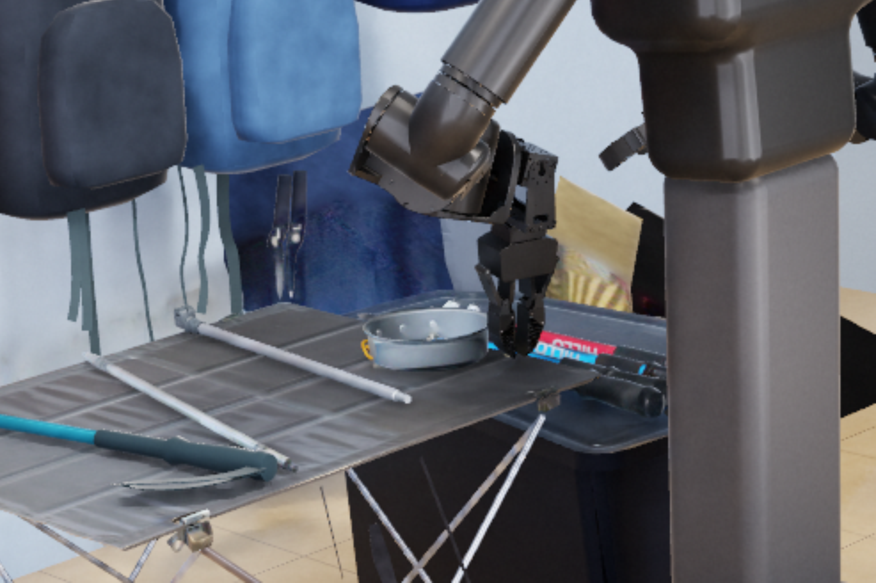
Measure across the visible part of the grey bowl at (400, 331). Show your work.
Physical size ≈ 14.7 cm
Edge pixels: (367, 339), (488, 339)
Size in pixels = 488 - 367 = 121 px
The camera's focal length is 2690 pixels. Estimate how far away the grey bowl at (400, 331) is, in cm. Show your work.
Distance from the camera = focal length * physical size / size in pixels = 2690 * 14.7 / 121 = 326.8 cm
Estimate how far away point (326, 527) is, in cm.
431.2
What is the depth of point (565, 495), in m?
3.317
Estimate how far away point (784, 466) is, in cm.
304.3
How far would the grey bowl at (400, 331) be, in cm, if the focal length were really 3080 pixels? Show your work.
Distance from the camera = focal length * physical size / size in pixels = 3080 * 14.7 / 121 = 374.2 cm
